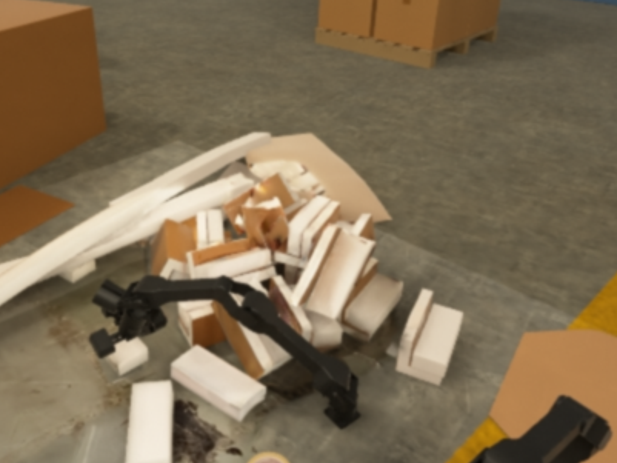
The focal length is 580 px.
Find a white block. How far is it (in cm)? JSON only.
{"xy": [153, 457], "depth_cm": 122.0}
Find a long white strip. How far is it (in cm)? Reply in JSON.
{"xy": [188, 171], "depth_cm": 219.2}
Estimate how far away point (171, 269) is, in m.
1.76
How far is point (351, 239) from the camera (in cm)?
154.0
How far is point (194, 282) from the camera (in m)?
1.31
